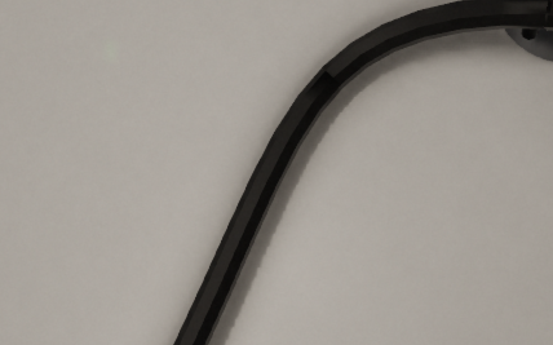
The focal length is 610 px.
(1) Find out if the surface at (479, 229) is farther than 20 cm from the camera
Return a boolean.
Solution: false
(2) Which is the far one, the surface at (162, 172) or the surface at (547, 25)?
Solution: the surface at (162, 172)
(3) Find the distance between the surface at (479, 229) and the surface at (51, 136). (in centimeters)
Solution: ~8.6 cm
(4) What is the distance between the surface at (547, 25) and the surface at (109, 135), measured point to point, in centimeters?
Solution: ~8.3 cm
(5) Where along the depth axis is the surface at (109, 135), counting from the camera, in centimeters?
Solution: ~12.4 cm
